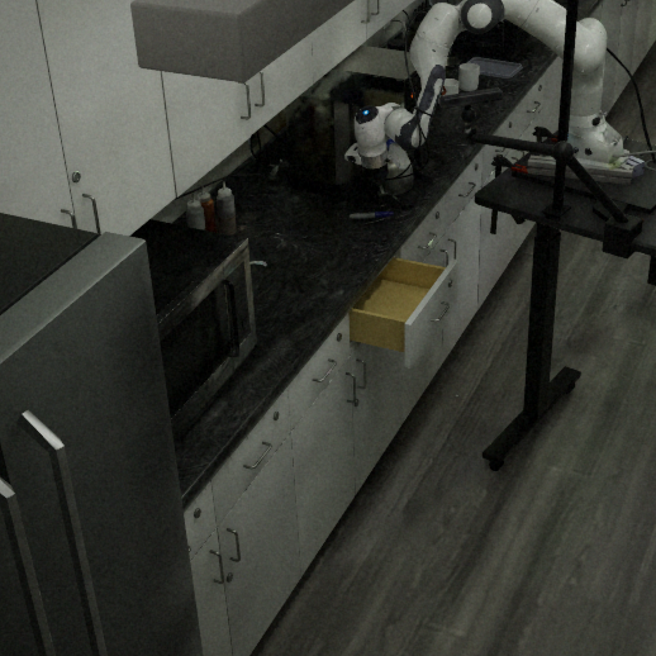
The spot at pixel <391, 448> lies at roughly 4.17 m from the camera.
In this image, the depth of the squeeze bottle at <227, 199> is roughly 3.64 m.
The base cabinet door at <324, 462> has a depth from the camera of 3.49 m.
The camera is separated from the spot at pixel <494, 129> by 4.36 m.
